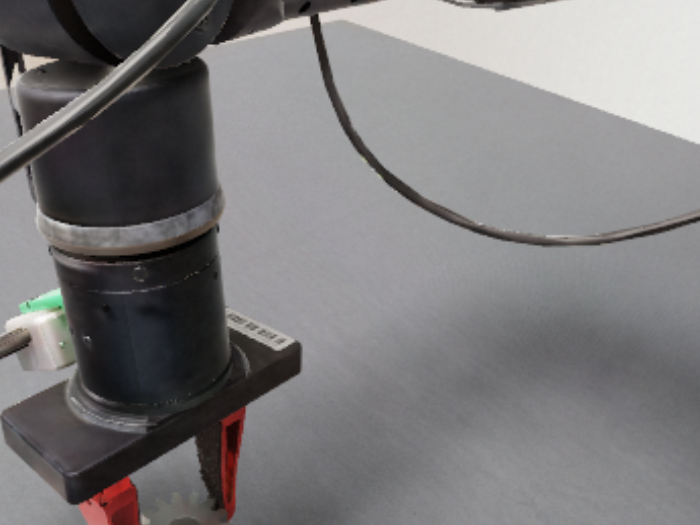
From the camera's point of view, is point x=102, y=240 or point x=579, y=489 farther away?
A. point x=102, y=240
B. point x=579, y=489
B. point x=579, y=489
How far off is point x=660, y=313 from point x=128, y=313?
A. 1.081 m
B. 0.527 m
B. 0.527 m
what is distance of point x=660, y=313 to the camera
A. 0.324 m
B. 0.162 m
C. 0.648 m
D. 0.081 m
C. 0.648 m
